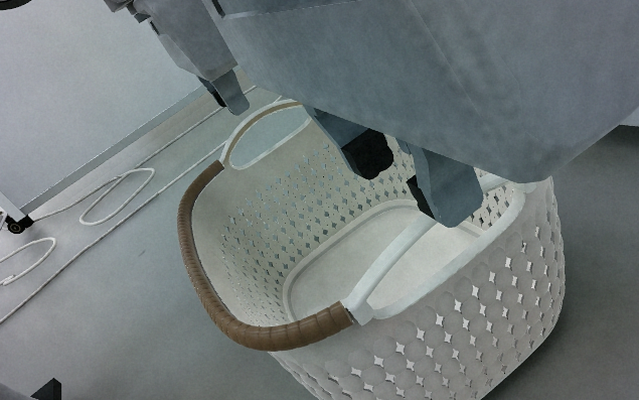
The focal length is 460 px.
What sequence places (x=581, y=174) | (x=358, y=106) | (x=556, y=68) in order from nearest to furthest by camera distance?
(x=556, y=68) < (x=358, y=106) < (x=581, y=174)

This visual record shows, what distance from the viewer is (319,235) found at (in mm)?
508

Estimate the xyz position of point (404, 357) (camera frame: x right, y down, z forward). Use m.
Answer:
(0.045, 0.083, 0.241)

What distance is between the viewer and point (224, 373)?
1.456 ft

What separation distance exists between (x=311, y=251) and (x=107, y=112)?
2.832 feet

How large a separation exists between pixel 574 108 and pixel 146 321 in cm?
60.7

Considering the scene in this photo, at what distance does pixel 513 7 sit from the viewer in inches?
2.45

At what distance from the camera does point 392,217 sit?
1.641 feet

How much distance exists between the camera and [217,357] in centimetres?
46.7

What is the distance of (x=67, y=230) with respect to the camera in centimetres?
109.5

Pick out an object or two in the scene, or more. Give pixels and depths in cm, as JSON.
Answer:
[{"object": "white laundry basket", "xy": [405, 343], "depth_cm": 23.6}]

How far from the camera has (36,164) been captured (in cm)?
109.8

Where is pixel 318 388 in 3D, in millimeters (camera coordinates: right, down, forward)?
(-1, 106, 258)

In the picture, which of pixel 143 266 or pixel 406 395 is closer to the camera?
pixel 406 395

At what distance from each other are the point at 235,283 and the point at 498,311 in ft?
0.68

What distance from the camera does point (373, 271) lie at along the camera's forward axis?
0.20 meters

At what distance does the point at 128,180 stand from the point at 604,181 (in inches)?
42.52

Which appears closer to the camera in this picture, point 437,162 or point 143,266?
point 437,162
